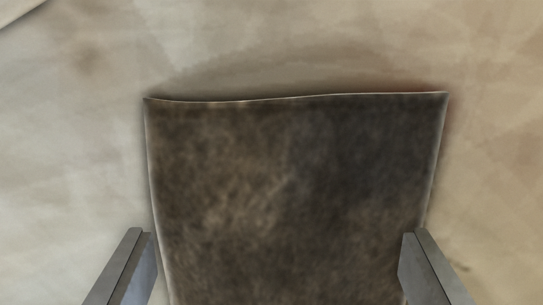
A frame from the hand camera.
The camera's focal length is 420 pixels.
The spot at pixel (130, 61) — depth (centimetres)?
13.4
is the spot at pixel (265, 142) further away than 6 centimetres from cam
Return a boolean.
True
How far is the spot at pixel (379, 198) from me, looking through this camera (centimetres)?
14.6
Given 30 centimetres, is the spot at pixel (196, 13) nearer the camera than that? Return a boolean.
True
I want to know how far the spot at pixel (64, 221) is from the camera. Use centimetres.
15.9
